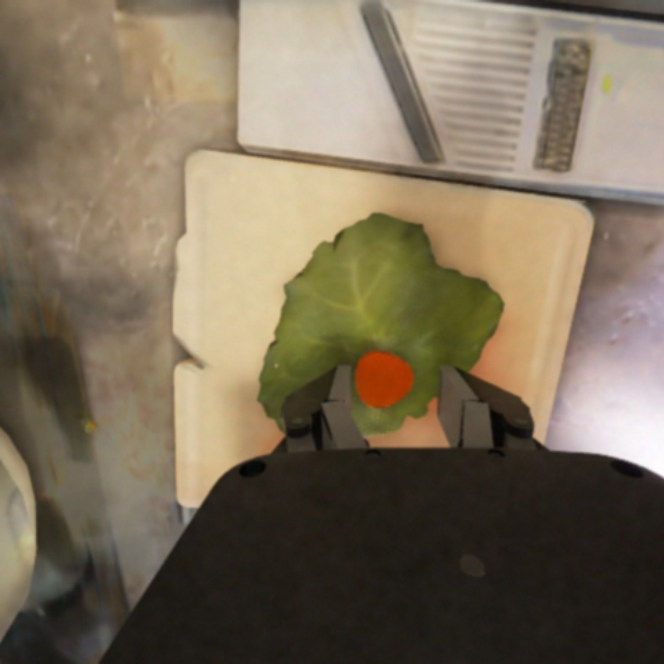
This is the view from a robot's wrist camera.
### Which is in closer range of the fingertips, the carrot slice at (379, 370) or the white cutting board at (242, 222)?
The carrot slice

### In the wrist view, how should the gripper be shifted to sit in line with the white mandoline slicer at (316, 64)? Give it in cm.
Left: 3.7 centimetres, up: 14.9 centimetres

### Do you need to move left to be aligned with pixel (534, 266)?
No

### How far forward of the tool tip is the white mandoline slicer, along the tool axis? Give it in cm.
2.5 centimetres

### How should I move — left/right, up/down — so the gripper aims at pixel (280, 306)? Give it in cm.
Left: 6.0 centimetres, up: 3.8 centimetres

### How far forward of the tool tip is pixel (534, 266), along the tool axis? Give it in cm.
2.2 centimetres

### What's the forward offset of pixel (280, 306) from the fingertips along the tool axis? Give it in cm.
2.1 centimetres

